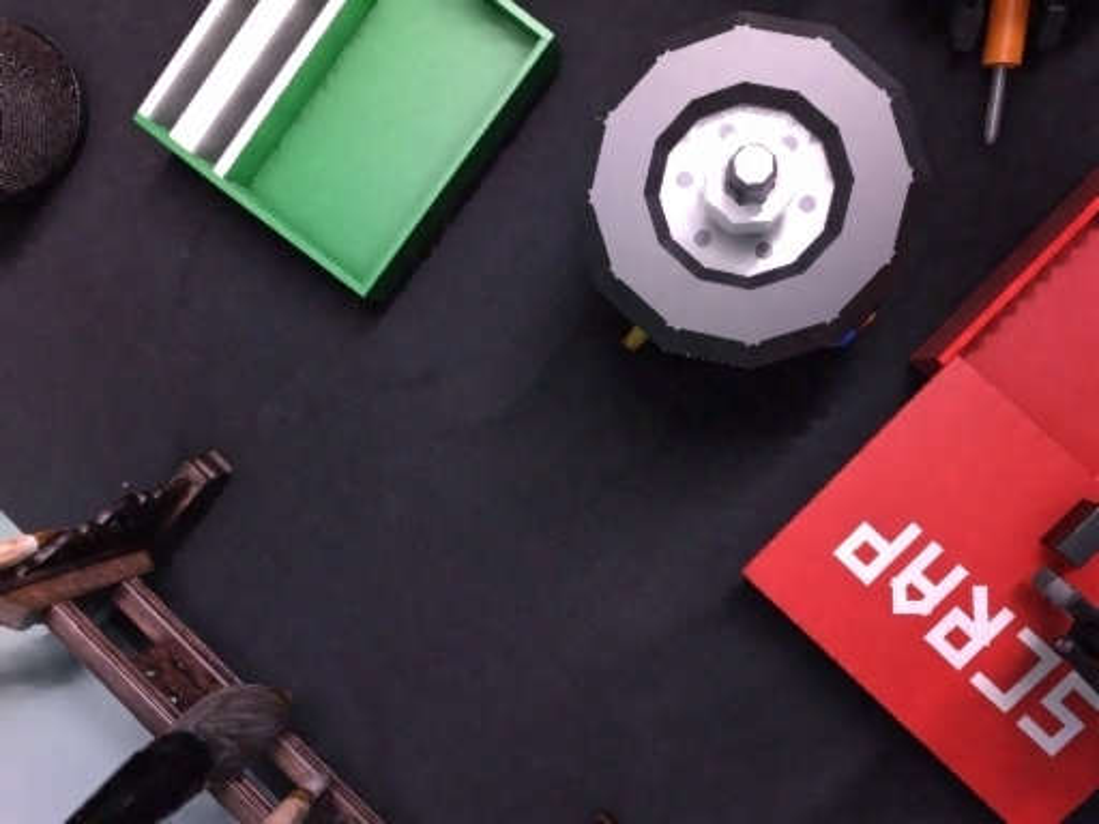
From the image, the width of the wheel is estimated at 11 cm.
Of the wheel and the green keep bin at (404,119), the lower depth value goes to the wheel.
The camera's distance to the dark brown brush rack at (63,578) comes out to 39 cm.
